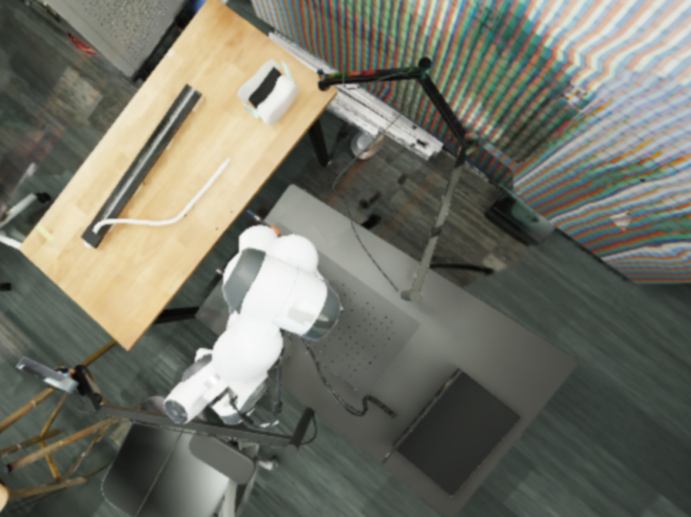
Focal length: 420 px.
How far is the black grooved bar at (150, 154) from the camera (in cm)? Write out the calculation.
Physical span ~ 68.3 cm
Endpoints: (88, 247), (196, 89)
Span in the image = sqrt((196 - 88)**2 + (247 - 89)**2) = 191 px
Depth = focal length * physical span / span in the image = 420 * 68.3 / 191 = 150.2 cm
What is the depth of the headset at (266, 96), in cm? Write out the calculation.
Physical span ~ 18.8 cm
Endpoints: (250, 113), (289, 73)
Span in the image = sqrt((289 - 250)**2 + (113 - 73)**2) = 56 px
Depth = focal length * physical span / span in the image = 420 * 18.8 / 56 = 141.0 cm
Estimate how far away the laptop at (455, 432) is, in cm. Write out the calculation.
Physical span ~ 34.0 cm
Endpoints: (422, 471), (490, 392)
Span in the image = sqrt((490 - 422)**2 + (471 - 392)**2) = 104 px
Depth = focal length * physical span / span in the image = 420 * 34.0 / 104 = 137.3 cm
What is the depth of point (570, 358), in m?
1.314
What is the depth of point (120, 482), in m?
1.693
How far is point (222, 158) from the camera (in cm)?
149.6
